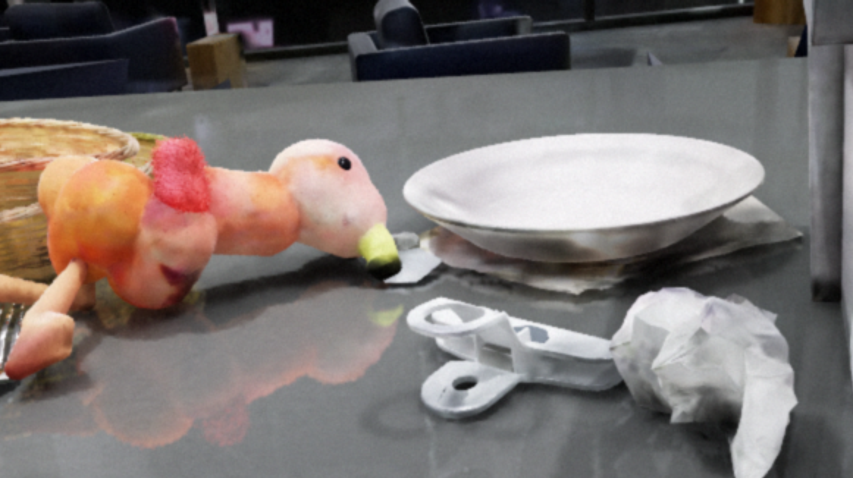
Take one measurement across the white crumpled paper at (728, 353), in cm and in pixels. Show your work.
True span: about 5.7 cm
Edge pixels: (671, 423), (764, 309)
Span in the image = sqrt((764 - 671)^2 + (423 - 309)^2) = 147 px
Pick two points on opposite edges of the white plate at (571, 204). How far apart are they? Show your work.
True span: about 18.9 cm
Edge pixels: (412, 209), (760, 186)
Span in the image = sqrt((760 - 412)^2 + (209 - 186)^2) = 349 px
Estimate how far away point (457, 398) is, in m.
0.410
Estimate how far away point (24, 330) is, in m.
0.475
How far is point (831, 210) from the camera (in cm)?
46.2
